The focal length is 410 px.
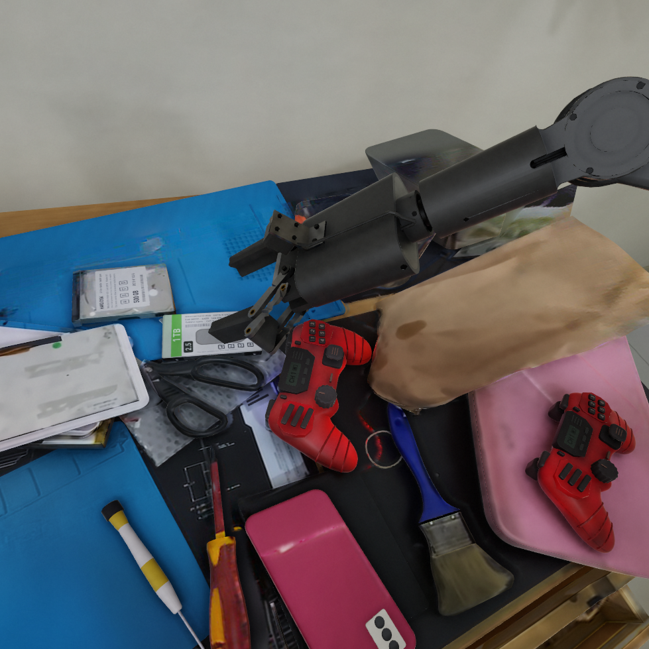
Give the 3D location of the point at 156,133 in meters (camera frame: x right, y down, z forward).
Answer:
(-0.243, -0.274, 0.591)

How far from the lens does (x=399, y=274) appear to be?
1.014 feet

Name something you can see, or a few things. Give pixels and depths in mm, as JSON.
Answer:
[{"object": "white flat panel", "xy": [69, 400], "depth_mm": 381}, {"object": "pink phone", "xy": [292, 536], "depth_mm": 366}, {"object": "red game controller", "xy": [316, 403], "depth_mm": 407}, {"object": "silver hard drive", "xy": [115, 295], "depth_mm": 465}]

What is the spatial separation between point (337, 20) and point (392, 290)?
377mm

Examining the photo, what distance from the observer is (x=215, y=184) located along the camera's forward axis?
0.702 metres

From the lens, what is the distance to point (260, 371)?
0.454m

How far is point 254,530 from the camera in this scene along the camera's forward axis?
0.361 meters

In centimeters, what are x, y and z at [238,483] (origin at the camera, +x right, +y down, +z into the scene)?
(-8.3, 15.4, 39.4)

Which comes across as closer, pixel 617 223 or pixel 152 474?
pixel 152 474

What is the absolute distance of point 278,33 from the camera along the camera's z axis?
0.550 m

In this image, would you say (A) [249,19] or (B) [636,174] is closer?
(B) [636,174]

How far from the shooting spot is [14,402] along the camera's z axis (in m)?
0.370

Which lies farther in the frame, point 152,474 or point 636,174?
point 152,474

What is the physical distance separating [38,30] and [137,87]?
0.110 meters

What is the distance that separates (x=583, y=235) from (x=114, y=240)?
0.715 m

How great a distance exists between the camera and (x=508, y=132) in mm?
904

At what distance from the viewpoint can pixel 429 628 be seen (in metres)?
0.362

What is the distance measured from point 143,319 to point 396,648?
40.4 centimetres
